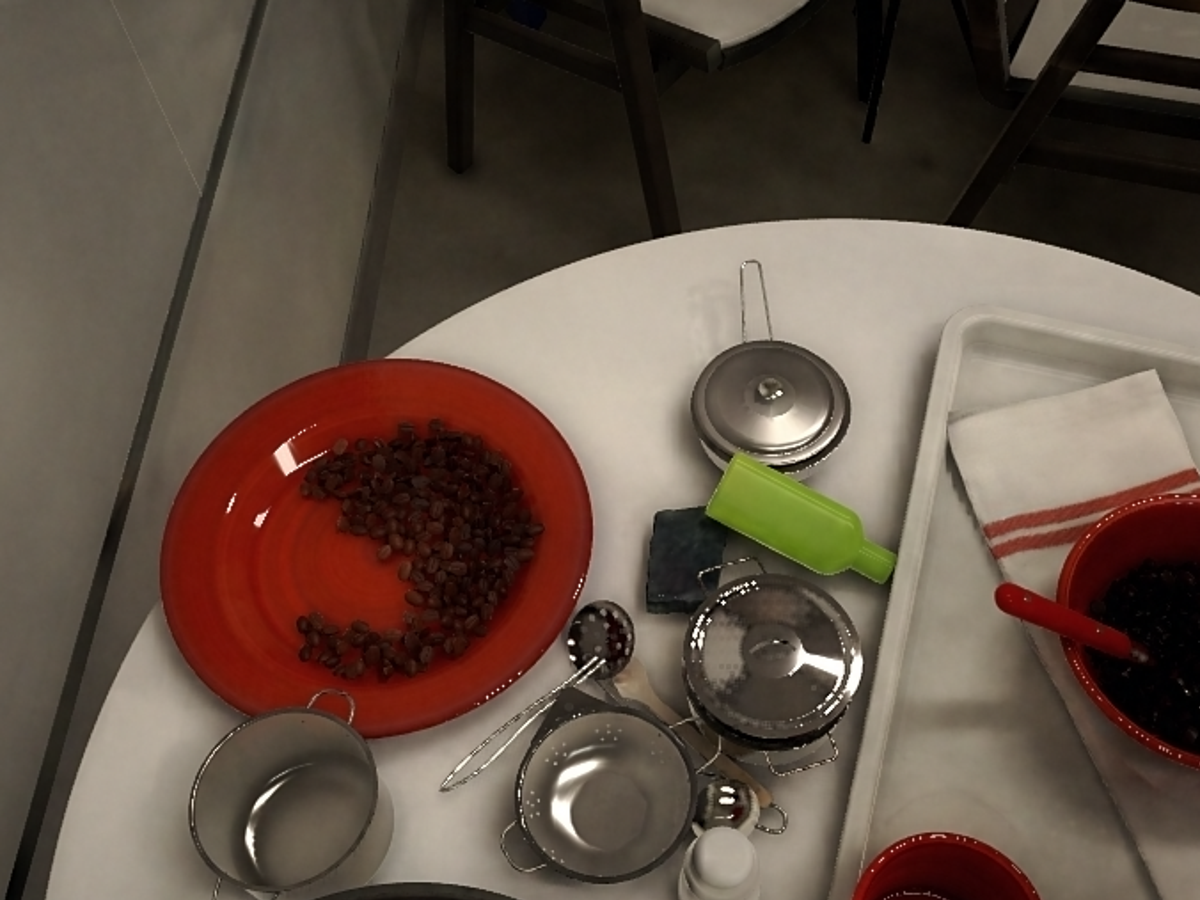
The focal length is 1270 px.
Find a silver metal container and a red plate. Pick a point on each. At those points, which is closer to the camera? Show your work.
Silver metal container: pixel (252, 826), depth ≈ 70.3 cm
Red plate: pixel (256, 561), depth ≈ 78.3 cm
Depths: 70.3 < 78.3
Closer to the camera: silver metal container
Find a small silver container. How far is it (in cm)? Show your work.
Pixel: (574, 780)
Edges: (516, 780), (695, 808)
Size in the image = √((695 − 516)² + (808 − 780)²) = 181 px
Actual size ≈ 9.5 cm
Distance = focal length × actual size ÷ size in the image = 1270 × 9.5 ÷ 181 = 66.7 cm
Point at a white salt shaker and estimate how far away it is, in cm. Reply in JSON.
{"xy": [732, 874], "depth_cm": 61.6}
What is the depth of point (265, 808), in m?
0.708
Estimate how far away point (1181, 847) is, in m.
0.677
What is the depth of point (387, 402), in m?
0.823
